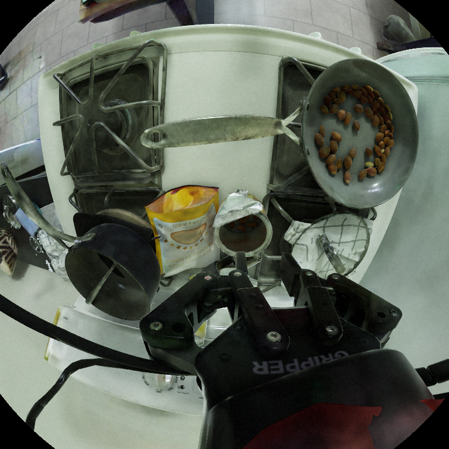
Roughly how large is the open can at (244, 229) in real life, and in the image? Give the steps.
Actual span ≈ 9.5 cm
Opposite edges: (219, 204), (264, 249)
Span in the image = √((264 − 219)² + (249 − 204)²) = 64 px
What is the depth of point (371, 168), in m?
0.23
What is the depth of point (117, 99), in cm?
25.0
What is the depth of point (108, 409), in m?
0.29
